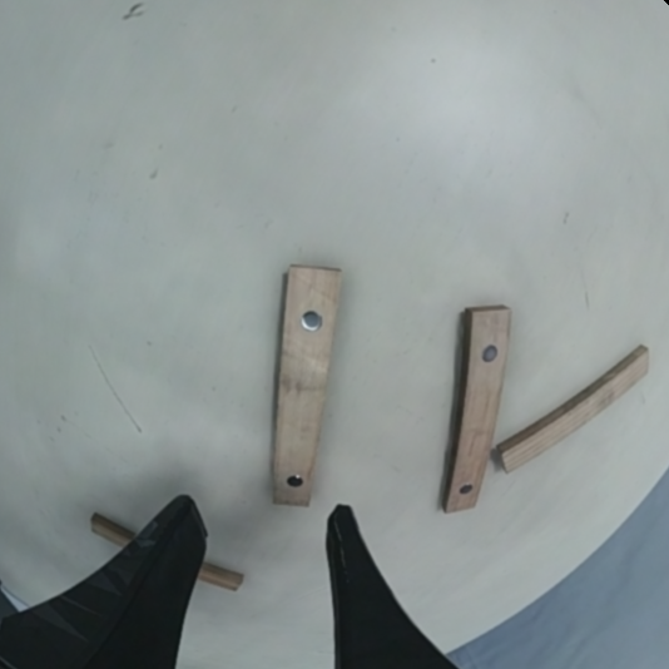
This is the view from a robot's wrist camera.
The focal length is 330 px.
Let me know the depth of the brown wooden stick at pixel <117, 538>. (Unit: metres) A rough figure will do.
0.15 m

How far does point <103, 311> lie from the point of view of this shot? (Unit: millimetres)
113 mm

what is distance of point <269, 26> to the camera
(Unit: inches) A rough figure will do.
3 in

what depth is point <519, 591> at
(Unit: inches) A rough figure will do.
9 in

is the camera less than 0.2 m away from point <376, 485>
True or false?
true

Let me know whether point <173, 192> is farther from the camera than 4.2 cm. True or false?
true

